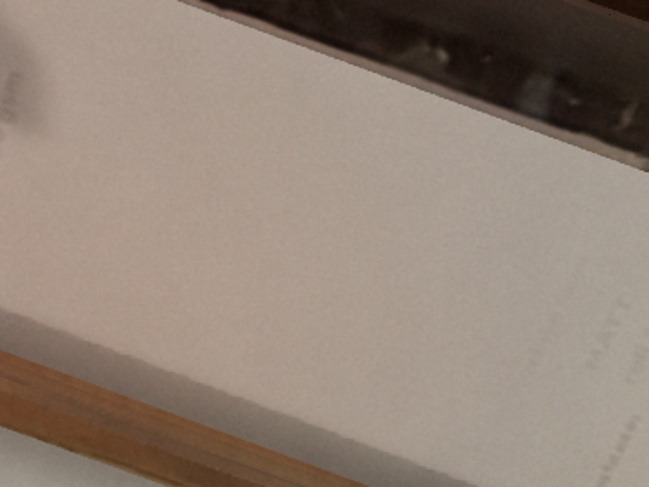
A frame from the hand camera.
Prompt: Tell me how far into the scene the spot at pixel (160,444) sits, measured from the camera.
Response: about 22.9 centimeters

Prompt: Based on this photo, what's the distance between the spot at pixel (232,468) and the spot at pixel (171,484)?
Response: about 1.2 centimeters

Prompt: Determine the distance from the spot at pixel (268,473) to the spot at pixel (160,444).
Response: about 2.2 centimeters

Prompt: How far does the camera sit from the spot at pixel (171,484)?
Response: about 23.0 centimeters

